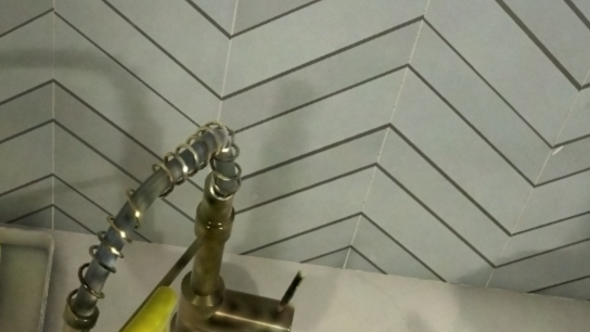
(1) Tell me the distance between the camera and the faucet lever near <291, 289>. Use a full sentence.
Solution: From the viewpoint of this photo, the faucet lever near <291, 289> is 1.36 m away.
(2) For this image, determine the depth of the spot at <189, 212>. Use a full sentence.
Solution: The spot at <189, 212> is at a depth of 1.46 m.
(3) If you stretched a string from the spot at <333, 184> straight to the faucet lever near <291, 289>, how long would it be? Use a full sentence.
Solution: The direct distance between the spot at <333, 184> and the faucet lever near <291, 289> works out to 0.11 m.
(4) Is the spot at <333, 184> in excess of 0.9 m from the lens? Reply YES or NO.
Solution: YES
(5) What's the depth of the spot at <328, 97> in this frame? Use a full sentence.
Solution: In camera coordinates, the spot at <328, 97> has a depth of 1.29 m.
